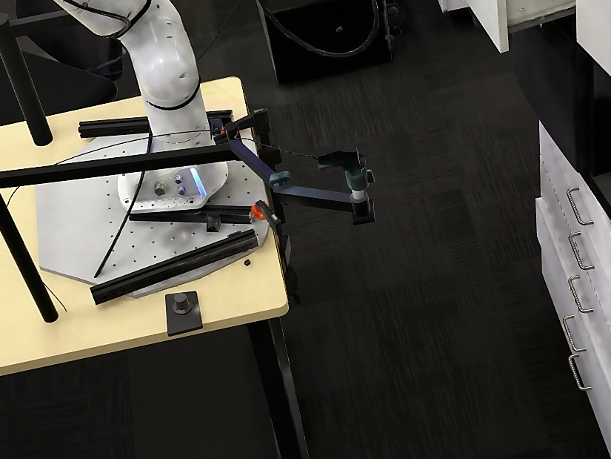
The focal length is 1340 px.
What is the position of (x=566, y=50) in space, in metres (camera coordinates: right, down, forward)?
(0.465, -0.319, 2.398)

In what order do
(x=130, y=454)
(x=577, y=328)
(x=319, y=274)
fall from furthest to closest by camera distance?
1. (x=319, y=274)
2. (x=130, y=454)
3. (x=577, y=328)

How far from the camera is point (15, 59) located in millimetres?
2728

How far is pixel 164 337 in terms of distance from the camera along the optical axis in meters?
2.497

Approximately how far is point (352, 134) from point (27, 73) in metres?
1.497

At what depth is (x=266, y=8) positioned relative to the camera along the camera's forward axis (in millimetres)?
2437

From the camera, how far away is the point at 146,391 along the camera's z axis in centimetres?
350.9

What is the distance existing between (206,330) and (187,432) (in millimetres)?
963

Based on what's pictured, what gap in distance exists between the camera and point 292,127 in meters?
4.143

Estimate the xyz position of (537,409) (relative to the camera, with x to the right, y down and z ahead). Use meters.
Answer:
(0.573, 0.444, 3.304)

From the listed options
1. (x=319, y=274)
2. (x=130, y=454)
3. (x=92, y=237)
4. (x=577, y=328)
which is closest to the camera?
(x=92, y=237)

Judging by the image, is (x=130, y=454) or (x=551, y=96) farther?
(x=130, y=454)

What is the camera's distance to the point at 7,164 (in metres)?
2.869

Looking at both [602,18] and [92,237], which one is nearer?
[602,18]

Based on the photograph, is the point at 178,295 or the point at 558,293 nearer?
the point at 178,295

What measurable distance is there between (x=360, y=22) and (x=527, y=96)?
58.95 inches

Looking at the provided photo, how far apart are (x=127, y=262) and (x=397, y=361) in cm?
107.4

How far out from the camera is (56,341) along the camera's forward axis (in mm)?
2505

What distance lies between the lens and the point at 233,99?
2921 millimetres

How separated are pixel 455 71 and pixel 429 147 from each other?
354mm

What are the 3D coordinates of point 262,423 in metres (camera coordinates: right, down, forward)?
(-0.109, 0.489, 3.389)

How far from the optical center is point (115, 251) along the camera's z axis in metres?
2.632

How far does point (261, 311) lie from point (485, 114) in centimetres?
177.0
